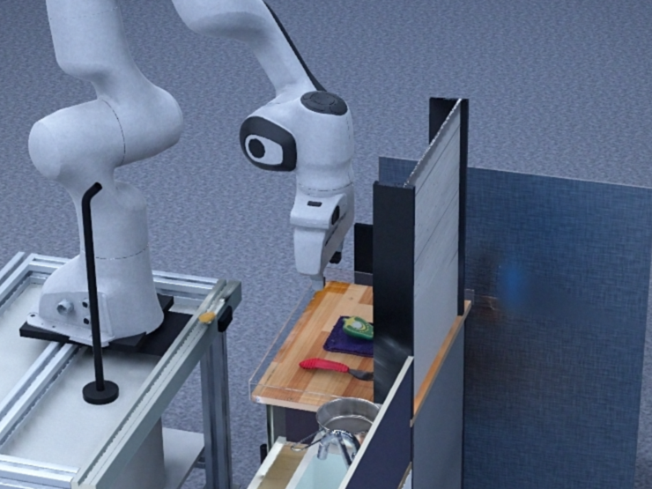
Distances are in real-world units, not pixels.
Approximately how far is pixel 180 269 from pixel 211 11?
5.301 feet

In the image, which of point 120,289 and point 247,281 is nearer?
point 120,289

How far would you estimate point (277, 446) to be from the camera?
9.529 ft

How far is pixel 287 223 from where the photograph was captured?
454.4 centimetres

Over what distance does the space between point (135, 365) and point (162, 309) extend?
0.110 metres

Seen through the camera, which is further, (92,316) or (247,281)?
(247,281)

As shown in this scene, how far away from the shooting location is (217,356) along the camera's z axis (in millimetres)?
3257

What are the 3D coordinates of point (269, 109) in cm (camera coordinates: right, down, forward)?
(-8.6, -20.3, 284.2)

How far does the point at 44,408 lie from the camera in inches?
115.73

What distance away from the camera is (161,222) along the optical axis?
179.42 inches

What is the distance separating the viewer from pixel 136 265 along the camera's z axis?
2998 mm

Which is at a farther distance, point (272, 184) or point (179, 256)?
point (272, 184)

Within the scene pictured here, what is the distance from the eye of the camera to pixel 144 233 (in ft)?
9.830

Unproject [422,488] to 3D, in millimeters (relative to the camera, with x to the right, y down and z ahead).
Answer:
(152, 384, 2965)

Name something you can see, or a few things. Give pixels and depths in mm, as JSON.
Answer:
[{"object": "fork", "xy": [365, 374], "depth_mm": 2941}]

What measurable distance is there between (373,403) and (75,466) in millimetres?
453

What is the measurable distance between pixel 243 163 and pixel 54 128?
2.012 meters

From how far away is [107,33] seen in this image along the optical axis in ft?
9.355
